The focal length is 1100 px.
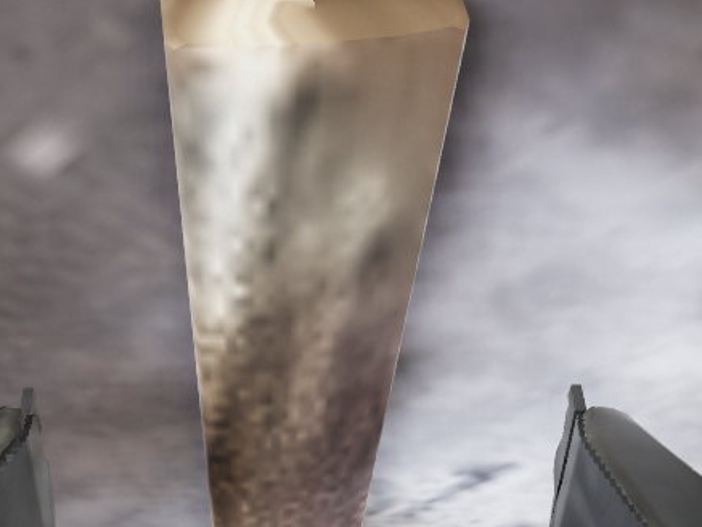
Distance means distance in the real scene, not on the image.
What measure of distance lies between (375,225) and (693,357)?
0.038 m

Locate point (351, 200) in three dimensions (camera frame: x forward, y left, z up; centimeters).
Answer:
(7.0, 0.0, 0.4)

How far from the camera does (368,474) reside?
10.4 centimetres

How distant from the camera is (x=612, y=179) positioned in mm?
77

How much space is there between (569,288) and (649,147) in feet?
0.053

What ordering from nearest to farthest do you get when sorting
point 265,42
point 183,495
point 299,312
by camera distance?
point 265,42
point 299,312
point 183,495

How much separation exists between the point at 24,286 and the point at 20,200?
10 mm

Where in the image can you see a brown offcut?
[302, 277]

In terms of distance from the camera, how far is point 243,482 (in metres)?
0.101

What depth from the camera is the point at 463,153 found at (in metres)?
0.074

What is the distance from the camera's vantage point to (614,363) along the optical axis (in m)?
0.097

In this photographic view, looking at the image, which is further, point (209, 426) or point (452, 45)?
point (209, 426)

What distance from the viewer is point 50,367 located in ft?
0.305

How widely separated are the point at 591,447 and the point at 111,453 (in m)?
0.049

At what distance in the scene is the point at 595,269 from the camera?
3.35 inches

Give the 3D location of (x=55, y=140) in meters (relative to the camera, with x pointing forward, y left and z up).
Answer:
(0.071, 0.019, 0.008)

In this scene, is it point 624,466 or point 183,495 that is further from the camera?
point 183,495

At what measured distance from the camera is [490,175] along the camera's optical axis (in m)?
0.076
